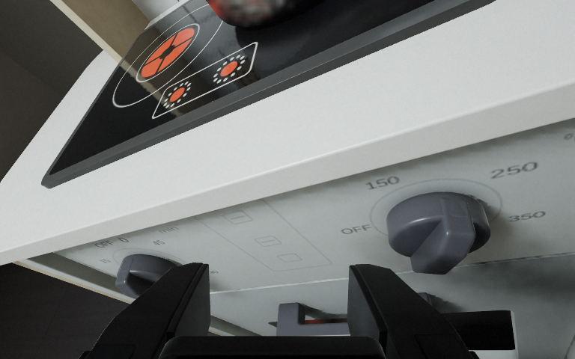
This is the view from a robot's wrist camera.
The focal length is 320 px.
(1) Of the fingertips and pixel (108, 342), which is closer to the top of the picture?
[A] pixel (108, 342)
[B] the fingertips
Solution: B
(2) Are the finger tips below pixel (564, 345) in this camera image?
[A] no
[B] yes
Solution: A
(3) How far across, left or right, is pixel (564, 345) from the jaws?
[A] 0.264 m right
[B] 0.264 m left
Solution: A
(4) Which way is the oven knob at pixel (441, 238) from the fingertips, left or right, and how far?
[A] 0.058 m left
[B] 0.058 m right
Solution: B
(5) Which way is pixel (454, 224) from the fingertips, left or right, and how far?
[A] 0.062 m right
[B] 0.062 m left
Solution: A
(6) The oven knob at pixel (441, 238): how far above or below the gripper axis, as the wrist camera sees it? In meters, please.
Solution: 0.015 m up
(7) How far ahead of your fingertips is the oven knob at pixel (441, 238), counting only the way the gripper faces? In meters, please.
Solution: 0.017 m
